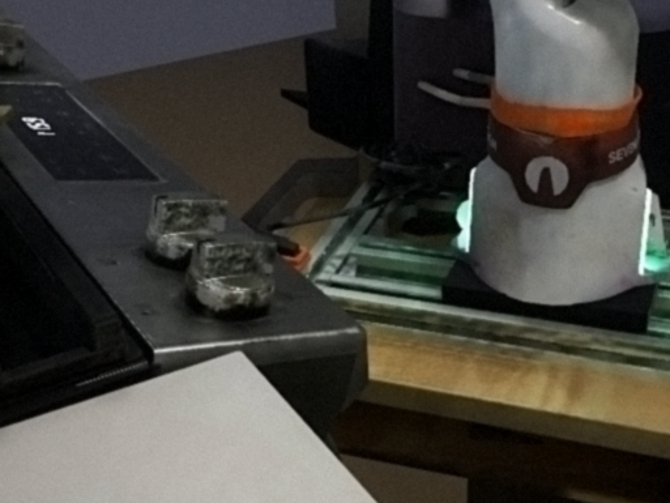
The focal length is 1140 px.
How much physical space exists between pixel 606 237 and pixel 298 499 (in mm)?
482

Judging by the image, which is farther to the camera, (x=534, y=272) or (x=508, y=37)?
(x=534, y=272)

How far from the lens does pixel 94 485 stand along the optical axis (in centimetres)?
53.0

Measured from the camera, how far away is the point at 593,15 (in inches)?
33.05

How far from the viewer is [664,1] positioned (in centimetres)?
102.1

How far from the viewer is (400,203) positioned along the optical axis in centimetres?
114.1

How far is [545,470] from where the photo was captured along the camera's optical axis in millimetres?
923

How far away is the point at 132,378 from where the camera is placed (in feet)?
1.993

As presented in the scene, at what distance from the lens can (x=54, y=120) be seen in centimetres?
95.7

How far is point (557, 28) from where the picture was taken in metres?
0.836

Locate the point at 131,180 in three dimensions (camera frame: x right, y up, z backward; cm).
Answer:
(-14.9, 5.2, -85.2)

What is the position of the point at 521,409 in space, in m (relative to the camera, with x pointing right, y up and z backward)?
(0.147, -0.125, -0.891)

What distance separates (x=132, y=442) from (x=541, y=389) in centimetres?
43.8

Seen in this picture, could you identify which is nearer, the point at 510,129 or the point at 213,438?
the point at 213,438

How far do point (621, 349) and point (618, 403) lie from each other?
0.047m

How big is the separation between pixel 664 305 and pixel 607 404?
0.419ft

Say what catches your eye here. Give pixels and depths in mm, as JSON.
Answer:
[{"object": "range knob", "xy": [217, 263], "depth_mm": 658}]
